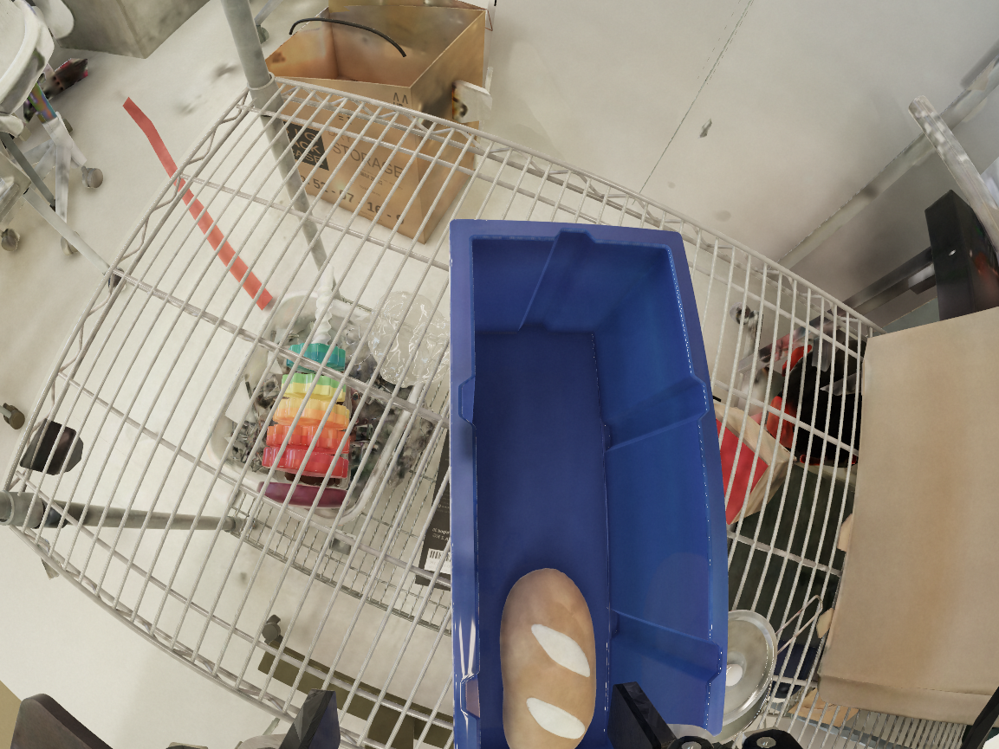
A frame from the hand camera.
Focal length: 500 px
Prompt: Which way is the spot at pixel (x=887, y=637) from the fingertips, left or right, and how far in m?
Response: Right: 0.355 m

Prompt: If the gripper moves 0.2 m in the direction it points, is it still short of the toy bread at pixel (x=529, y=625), or not? Return a boolean.
Response: False

Prompt: What is the current distance between the fingertips and the spot at pixel (x=539, y=530) in m?
Response: Approximately 0.199 m

Prompt: Measure how far the spot at pixel (x=476, y=435) is from the gripper's fingertips. Give it in m.
Response: Approximately 0.219 m

Prompt: In the eye-in-hand camera, how far vertically is the spot at pixel (x=887, y=637) from the gripper's approach line in m?
Response: Down: 0.103 m

Prompt: My fingers vs the toy bread: how far apart, left to right in m?
Response: Right: 0.039 m

